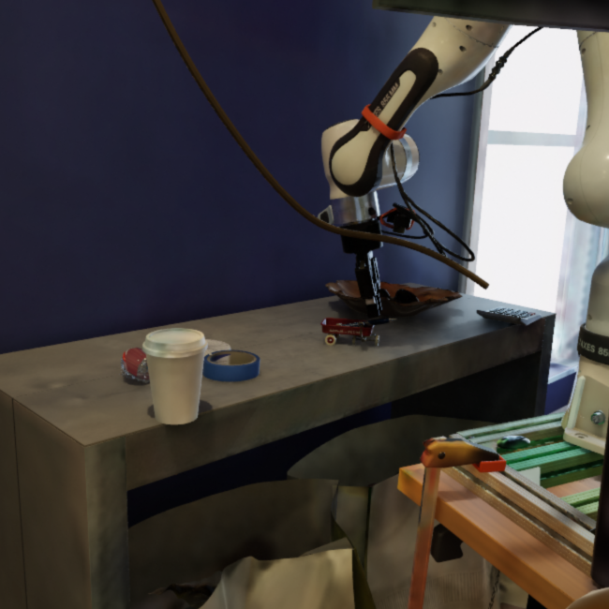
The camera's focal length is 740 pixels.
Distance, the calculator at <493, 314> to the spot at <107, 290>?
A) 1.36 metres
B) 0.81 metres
B) 0.81 metres

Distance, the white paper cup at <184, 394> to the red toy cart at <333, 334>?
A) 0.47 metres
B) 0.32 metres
A) 0.47 metres

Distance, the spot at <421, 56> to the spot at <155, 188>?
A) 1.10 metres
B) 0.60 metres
B) 0.60 metres

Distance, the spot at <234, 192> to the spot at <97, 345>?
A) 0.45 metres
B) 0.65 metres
A) 0.45 metres

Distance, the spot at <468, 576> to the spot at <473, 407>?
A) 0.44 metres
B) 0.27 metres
A) 0.44 metres

